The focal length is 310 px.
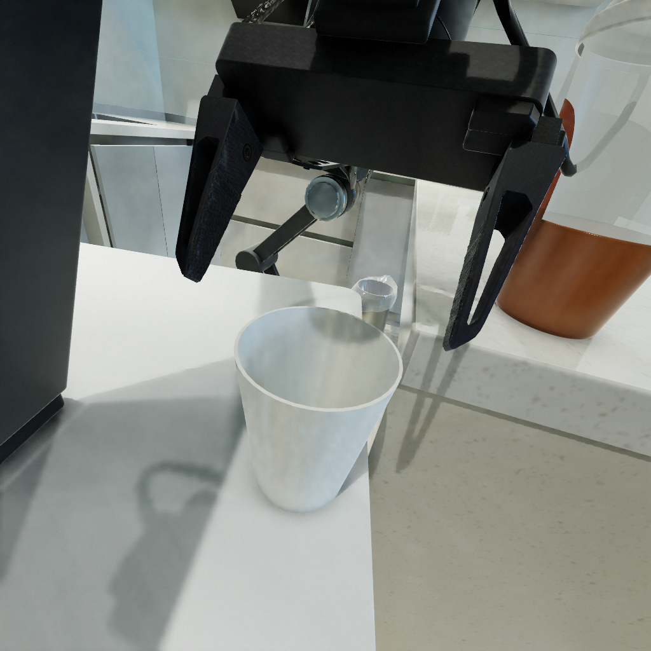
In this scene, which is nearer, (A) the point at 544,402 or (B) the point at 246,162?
(B) the point at 246,162

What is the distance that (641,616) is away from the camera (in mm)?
227

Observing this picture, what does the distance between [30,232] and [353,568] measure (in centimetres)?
19.7

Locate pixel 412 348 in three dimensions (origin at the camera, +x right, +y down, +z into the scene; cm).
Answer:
(4.7, 1.3, 16.6)

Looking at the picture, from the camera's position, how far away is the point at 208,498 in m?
0.166

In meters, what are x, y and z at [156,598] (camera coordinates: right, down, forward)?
(-0.071, 0.115, 0.129)

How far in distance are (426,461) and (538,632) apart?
231 mm

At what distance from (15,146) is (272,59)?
8.6cm

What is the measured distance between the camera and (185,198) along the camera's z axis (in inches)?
4.84

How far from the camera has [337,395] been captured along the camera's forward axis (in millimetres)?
190

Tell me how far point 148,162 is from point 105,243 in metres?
0.399

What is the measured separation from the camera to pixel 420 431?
0.647 ft

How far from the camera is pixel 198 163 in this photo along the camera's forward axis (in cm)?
12.5

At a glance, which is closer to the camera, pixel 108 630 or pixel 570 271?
pixel 108 630

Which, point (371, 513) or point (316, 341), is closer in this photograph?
point (316, 341)

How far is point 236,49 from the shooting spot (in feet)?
0.367

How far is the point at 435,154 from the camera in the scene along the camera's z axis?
0.403 feet
